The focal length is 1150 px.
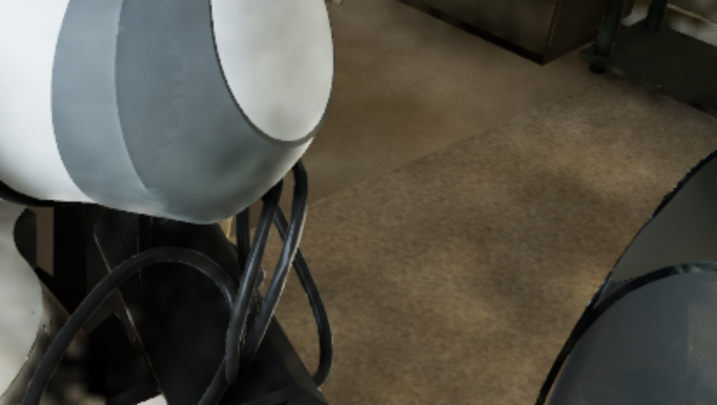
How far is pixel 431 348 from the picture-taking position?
5.599 feet

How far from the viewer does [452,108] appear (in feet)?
7.698

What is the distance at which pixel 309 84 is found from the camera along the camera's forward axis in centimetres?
33.5

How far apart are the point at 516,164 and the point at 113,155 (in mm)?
1917

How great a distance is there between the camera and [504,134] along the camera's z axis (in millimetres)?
2285

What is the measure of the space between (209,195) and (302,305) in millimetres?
1426

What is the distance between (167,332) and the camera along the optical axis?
40.6cm

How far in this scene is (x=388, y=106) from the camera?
7.592 ft

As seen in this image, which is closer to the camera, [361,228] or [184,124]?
[184,124]

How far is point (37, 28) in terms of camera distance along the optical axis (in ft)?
1.032

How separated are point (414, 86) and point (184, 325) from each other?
6.655 ft

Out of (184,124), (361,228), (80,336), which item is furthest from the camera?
(361,228)

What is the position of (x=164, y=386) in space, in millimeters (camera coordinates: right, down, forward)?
(-67, 63, 395)

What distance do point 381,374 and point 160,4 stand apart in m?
1.377

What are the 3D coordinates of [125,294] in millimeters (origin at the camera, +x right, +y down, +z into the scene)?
(-88, 35, 433)

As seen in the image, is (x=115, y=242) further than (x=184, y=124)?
Yes

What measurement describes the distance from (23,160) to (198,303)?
10.1cm

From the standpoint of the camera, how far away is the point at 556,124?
2.353 m

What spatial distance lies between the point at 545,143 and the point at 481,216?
327mm

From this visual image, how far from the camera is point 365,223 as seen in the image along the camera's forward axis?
1.955 metres

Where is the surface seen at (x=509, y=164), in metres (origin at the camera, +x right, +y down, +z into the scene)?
(0.283, -0.072, 2.191)

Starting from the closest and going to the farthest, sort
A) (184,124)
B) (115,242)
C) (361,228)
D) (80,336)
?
(184,124)
(80,336)
(115,242)
(361,228)
